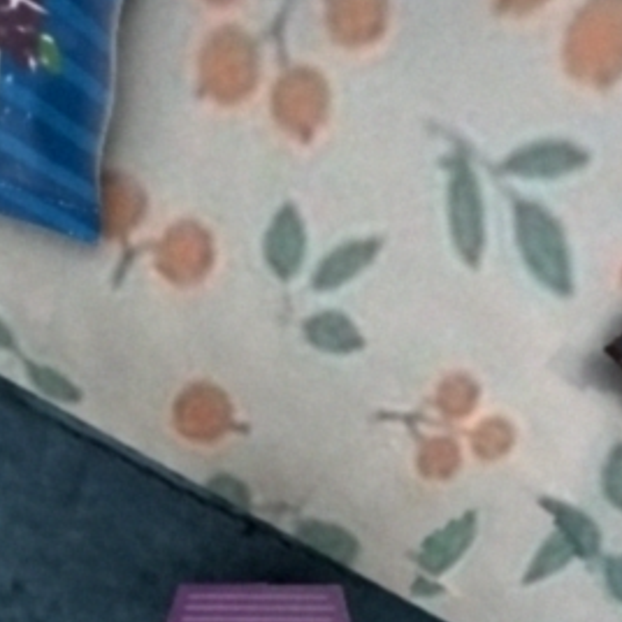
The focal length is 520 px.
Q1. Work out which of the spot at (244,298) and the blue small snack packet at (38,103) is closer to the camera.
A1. blue small snack packet at (38,103)

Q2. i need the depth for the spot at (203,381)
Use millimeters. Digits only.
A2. 201

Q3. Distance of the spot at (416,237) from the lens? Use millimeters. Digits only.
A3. 208

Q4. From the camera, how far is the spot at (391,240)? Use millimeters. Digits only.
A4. 207

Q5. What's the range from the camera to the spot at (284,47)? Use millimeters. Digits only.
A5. 202

